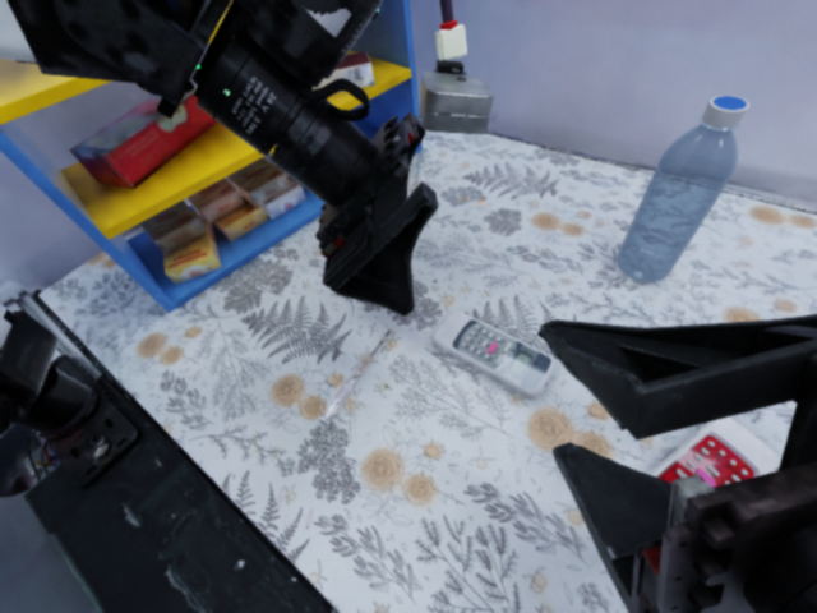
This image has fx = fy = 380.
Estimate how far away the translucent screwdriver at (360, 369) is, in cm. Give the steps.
True size ≈ 13.4 cm
Edges: (321, 423), (390, 329)
Size in pixels = √((390 - 321)² + (423 - 329)²) = 117 px
Distance from the camera = focal length × true size / size in pixels = 380 × 13.4 / 117 = 43.5 cm
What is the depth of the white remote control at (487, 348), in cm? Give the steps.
True size ≈ 13.4 cm
Edges: (441, 323), (547, 382)
Size in pixels = √((547 - 441)² + (382 - 323)²) = 121 px
Distance from the camera = focal length × true size / size in pixels = 380 × 13.4 / 121 = 42.1 cm
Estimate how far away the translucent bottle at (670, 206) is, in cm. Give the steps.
True size ≈ 18.0 cm
Edges: (627, 275), (721, 127)
Size in pixels = √((721 - 627)² + (275 - 127)²) = 175 px
Distance from the camera = focal length × true size / size in pixels = 380 × 18.0 / 175 = 39.1 cm
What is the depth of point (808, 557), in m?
0.108
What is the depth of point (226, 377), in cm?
46.2
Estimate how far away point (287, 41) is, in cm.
20.7
